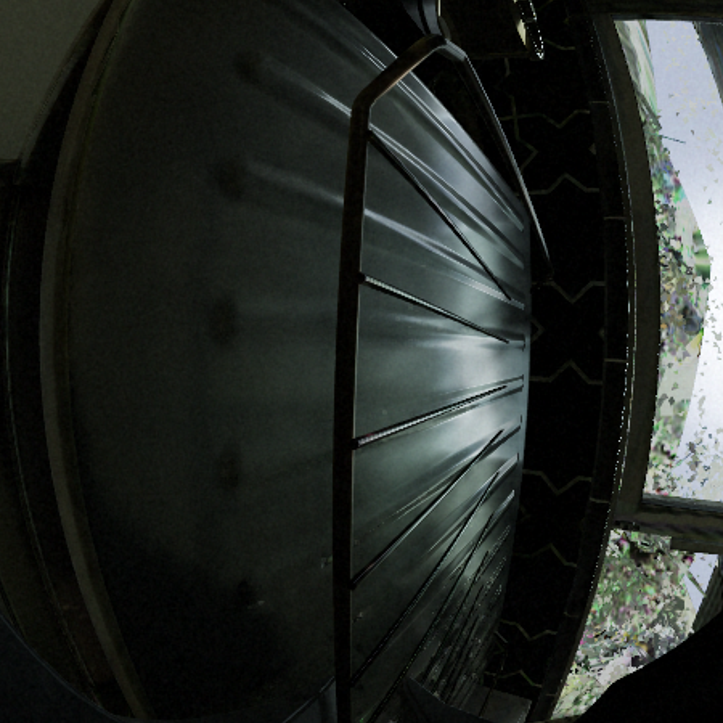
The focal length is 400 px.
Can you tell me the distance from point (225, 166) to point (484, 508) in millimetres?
211

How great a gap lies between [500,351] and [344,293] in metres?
0.175

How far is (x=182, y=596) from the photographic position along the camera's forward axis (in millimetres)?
62

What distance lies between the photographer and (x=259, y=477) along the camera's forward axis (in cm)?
7.9

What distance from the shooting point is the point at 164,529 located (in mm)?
61

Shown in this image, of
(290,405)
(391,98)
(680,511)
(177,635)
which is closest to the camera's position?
(177,635)

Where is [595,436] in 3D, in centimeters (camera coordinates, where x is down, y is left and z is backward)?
(7.5, -25.0, -37.3)

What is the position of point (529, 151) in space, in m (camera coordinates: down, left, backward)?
(-0.253, -0.192, -0.403)

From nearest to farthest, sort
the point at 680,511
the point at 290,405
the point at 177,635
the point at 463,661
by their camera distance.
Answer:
1. the point at 177,635
2. the point at 290,405
3. the point at 463,661
4. the point at 680,511

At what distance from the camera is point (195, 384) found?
0.067 m

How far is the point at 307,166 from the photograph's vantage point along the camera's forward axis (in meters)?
0.088

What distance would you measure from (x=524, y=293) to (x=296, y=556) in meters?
0.243

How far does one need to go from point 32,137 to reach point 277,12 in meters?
0.128

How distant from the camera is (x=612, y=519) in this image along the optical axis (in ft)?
1.323

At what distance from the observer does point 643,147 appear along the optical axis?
0.370m

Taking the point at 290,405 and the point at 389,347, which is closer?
the point at 290,405

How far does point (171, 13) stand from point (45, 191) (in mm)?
183

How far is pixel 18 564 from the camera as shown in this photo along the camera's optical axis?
150 mm

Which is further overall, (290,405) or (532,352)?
(532,352)

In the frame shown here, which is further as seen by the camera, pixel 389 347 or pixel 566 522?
pixel 566 522

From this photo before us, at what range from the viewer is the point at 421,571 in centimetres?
14.7

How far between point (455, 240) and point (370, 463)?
0.328 ft

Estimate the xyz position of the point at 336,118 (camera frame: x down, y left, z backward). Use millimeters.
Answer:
(-64, 7, -93)
